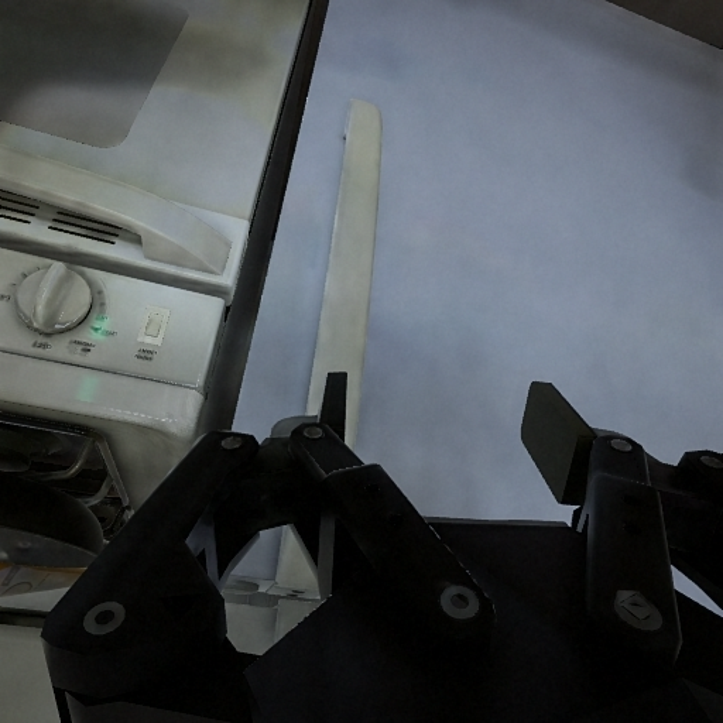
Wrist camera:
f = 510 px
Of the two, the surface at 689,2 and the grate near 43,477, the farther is the surface at 689,2.
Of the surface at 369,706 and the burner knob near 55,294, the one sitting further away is the burner knob near 55,294.
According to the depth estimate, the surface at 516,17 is 0.69 meters from the camera.
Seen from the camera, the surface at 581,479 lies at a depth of 0.13 meters.
